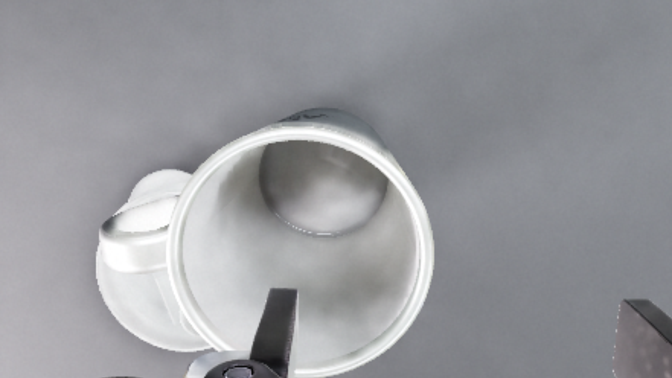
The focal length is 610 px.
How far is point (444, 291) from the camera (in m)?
0.333
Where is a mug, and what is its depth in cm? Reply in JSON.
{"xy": [311, 198], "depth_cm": 31.1}
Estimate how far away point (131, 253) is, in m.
0.213
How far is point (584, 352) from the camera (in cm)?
34.5
